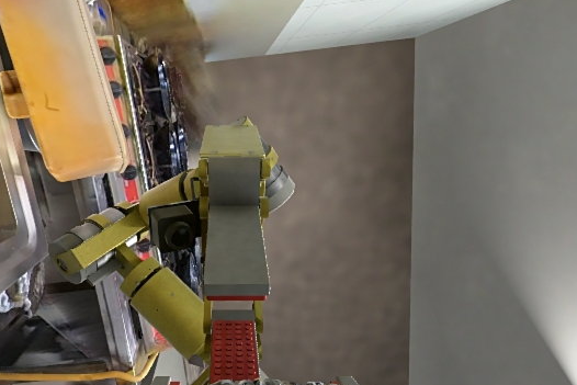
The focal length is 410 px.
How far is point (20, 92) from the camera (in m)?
0.673
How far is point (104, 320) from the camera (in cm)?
118.4
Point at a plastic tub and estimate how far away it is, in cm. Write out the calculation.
Pixel: (45, 1)
Edge pixels: (19, 87), (103, 62)
Apparent size = √((103 - 19)² + (87 - 62)²) = 88 px
Physical size ≈ 12.5 cm
Distance = focal length × physical size / apparent size = 410 × 12.5 / 88 = 58.2 cm
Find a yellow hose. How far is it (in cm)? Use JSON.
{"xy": [87, 376], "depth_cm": 118.8}
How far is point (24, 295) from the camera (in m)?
1.271
